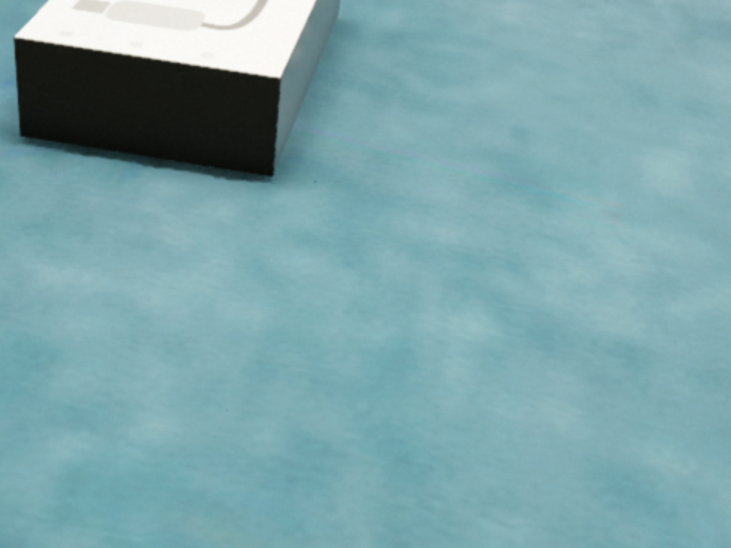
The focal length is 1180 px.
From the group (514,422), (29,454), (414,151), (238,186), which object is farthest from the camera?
(414,151)

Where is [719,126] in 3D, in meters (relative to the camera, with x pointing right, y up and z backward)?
(0.103, 0.043, -0.350)

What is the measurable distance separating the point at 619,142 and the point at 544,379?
11.4 cm

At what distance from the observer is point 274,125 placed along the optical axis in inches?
11.36

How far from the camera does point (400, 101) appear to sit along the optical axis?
0.34m

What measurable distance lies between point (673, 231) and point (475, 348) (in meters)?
0.08

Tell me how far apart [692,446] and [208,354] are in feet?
0.32

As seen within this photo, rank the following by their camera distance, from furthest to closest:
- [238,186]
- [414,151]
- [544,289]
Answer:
[414,151]
[238,186]
[544,289]

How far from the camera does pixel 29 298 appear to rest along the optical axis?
24.6cm

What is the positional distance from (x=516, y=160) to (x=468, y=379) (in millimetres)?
96

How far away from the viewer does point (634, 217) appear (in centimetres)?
30.2

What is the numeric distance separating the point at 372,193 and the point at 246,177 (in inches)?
1.26

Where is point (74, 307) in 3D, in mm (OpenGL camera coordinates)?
(-61, -7, -245)

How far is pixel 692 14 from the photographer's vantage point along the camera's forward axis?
1.387 ft

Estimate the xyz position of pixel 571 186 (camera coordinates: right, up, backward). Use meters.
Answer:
(0.054, 0.023, -0.311)

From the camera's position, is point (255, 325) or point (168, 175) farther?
point (168, 175)

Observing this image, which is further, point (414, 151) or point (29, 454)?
point (414, 151)

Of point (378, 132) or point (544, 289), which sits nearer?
point (544, 289)

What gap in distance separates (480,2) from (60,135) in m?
0.17

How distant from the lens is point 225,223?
0.28m

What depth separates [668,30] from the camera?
408 millimetres

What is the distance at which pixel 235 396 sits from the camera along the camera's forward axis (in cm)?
22.8

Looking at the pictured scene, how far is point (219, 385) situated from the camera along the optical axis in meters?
0.23
